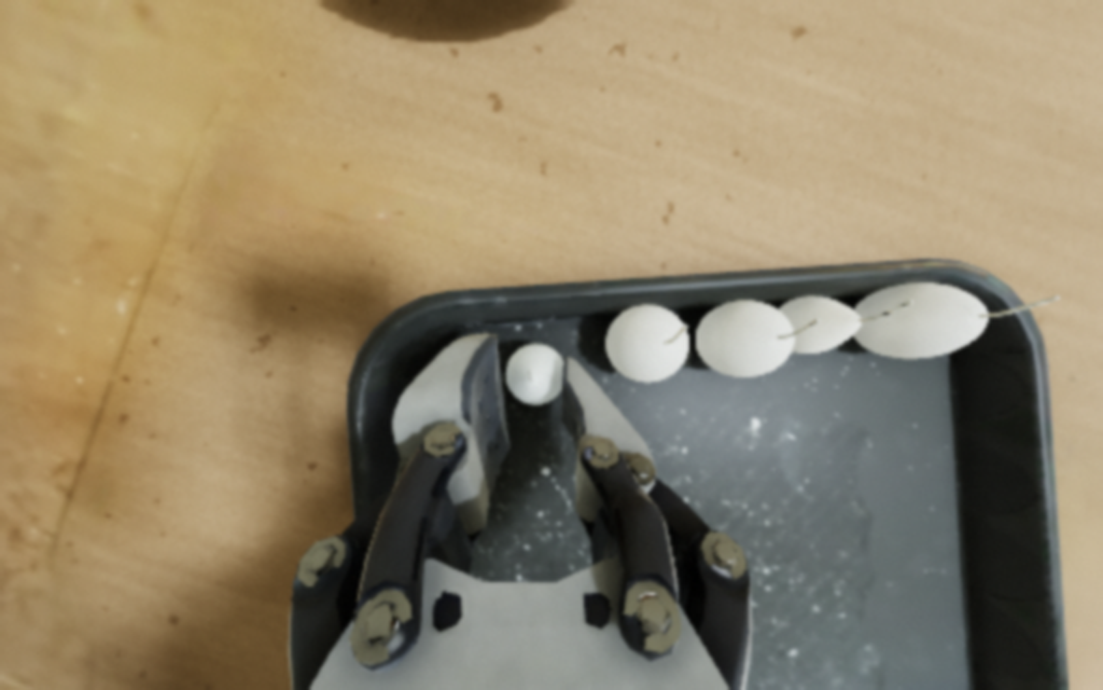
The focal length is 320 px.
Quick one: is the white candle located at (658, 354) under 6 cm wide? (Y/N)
Y
